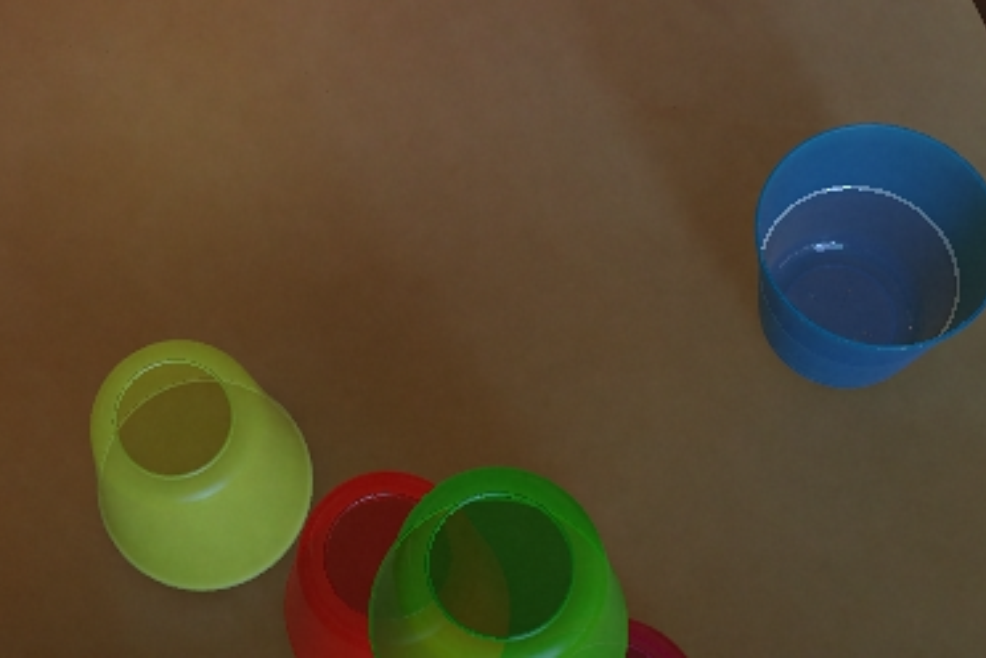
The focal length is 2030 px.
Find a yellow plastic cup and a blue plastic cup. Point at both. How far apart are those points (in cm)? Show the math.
Yellow plastic cup: at (226, 462), depth: about 65.5 cm
Blue plastic cup: at (878, 282), depth: about 69.5 cm
Gap across the image: about 23.0 cm
Depth gap = 69.5 - 65.5 = 4.0 cm
Total distance = sqrt(gap across the image^2 + depth gap^2) = sqrt(23.0^2 + 4.0^2) = 23.3 cm
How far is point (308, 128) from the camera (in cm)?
79.1
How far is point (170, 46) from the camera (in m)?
0.81
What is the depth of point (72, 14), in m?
0.82
